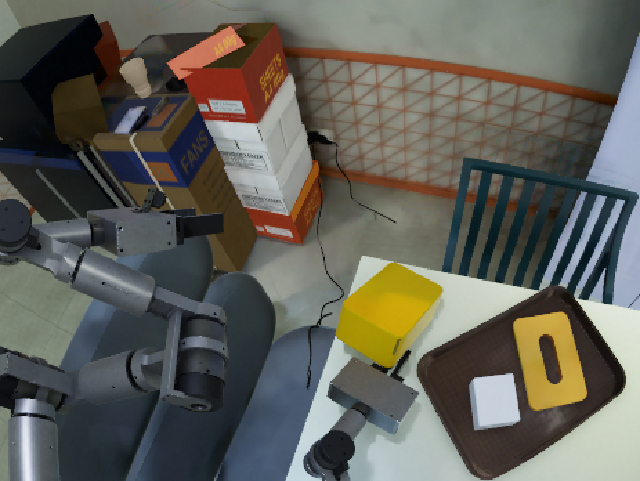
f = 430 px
distance camera the yellow tissue box seen at <400, 304>
81.9cm from the camera.
Work out how far the red paper carton seen at <255, 86> is from the camera's viewpoint.
Roughly 129.9cm.
Measure how far the white paper carton seen at <281, 115> and the red paper carton seen at <255, 86> are from each other.
Close to 23.1cm.
what's the real distance the salmon carton lid seen at <210, 49> to the spot at <202, 274>
Approximately 72.3cm.
Tell me the distance between the camera and the brown tray seen at <436, 369>.
86.2cm.
What's the distance from my viewpoint to the salmon carton lid seen at <210, 49>?
Approximately 120.0cm.
depth from camera for the spot at <105, 368>
About 54.3cm.
